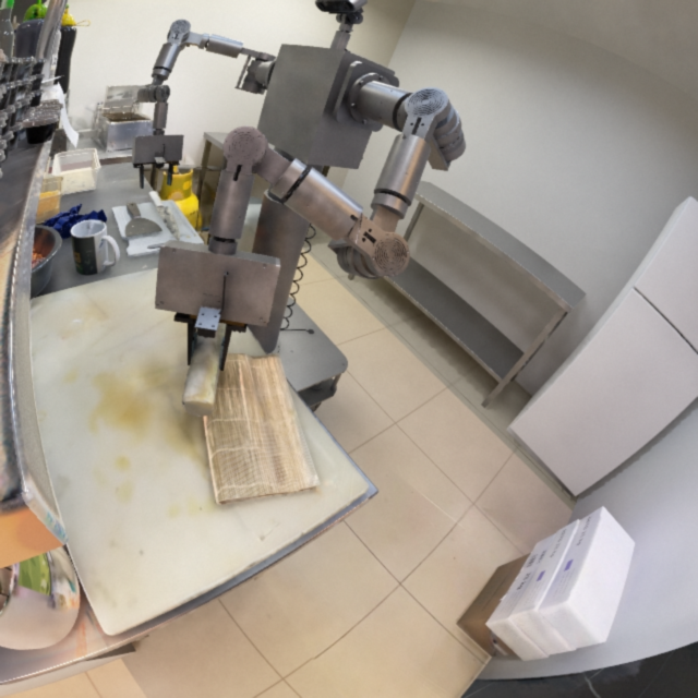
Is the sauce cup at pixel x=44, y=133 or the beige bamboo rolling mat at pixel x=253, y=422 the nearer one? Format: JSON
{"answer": "sauce cup"}
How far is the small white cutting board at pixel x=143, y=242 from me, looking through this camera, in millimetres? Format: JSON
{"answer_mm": 717}
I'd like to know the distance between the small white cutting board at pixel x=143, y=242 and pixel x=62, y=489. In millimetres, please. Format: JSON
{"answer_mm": 621}
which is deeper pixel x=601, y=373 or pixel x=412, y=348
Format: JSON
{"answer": "pixel x=412, y=348"}
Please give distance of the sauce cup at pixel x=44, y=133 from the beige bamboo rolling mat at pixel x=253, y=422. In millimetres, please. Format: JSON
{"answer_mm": 458}
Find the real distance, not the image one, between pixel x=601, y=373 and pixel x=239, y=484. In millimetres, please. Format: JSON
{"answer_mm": 1809}
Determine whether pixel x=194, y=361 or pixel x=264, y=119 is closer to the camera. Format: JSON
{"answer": "pixel x=194, y=361"}
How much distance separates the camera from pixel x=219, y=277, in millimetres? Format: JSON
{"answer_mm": 393}
